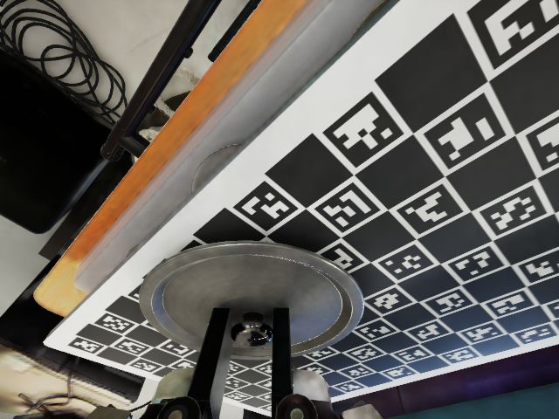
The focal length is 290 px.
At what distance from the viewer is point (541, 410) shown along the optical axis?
0.166 metres

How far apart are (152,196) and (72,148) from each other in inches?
25.01

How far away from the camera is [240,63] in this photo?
11.4 centimetres

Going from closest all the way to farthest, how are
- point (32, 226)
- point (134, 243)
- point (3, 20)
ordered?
1. point (134, 243)
2. point (3, 20)
3. point (32, 226)

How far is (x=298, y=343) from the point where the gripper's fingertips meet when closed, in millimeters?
43

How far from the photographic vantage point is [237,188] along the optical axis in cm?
9.4

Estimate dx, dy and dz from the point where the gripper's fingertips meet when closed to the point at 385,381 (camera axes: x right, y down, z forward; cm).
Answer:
(8.6, 7.2, 7.5)

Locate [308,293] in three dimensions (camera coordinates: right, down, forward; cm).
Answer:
(1.2, 3.5, 12.0)

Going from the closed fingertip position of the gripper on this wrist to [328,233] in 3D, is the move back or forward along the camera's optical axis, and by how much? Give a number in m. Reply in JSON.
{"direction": "back", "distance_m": 0.019}

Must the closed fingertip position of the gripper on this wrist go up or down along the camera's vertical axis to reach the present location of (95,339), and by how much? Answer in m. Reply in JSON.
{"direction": "down", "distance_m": 0.027}

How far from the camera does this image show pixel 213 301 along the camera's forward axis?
4.78 inches

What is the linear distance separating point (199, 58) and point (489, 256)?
68.1cm

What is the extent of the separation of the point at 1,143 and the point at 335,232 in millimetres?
803

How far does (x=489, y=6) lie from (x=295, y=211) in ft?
0.232

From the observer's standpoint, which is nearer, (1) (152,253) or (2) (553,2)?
(2) (553,2)

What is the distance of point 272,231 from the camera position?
107 mm

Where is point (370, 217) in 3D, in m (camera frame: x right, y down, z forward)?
(0.032, 0.003, 0.101)

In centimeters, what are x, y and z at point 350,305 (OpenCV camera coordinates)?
(3.1, 4.2, 12.4)

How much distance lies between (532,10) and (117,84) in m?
0.782

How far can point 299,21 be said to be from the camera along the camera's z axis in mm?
98

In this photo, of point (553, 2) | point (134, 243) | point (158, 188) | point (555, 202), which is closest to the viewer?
point (553, 2)

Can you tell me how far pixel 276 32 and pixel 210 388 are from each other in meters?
0.125

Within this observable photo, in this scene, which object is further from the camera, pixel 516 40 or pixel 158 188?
pixel 158 188

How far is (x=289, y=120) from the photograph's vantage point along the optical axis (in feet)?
0.258

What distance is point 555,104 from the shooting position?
7.4 cm

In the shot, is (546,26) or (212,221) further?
(212,221)

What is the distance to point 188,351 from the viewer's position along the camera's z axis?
0.176 metres
